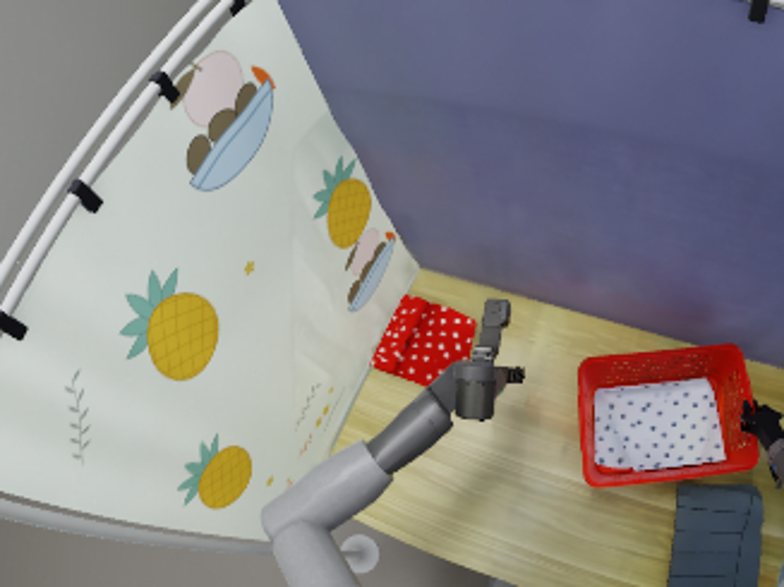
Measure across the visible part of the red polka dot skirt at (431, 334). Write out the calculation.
True size ≈ 18.7 cm
Edges: (410, 380), (445, 306)
Apparent size = √((445 - 410)² + (380 - 306)²) = 82 px
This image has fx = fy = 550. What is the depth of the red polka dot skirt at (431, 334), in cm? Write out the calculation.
Distance from the camera = focal length · true size / apparent size = 550 · 18.7 / 82 = 125.4 cm
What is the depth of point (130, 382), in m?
0.636
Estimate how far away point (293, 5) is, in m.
0.721
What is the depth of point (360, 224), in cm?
104.6
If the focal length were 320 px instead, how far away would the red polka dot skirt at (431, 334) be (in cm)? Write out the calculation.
Distance from the camera = focal length · true size / apparent size = 320 · 18.7 / 82 = 73.0 cm
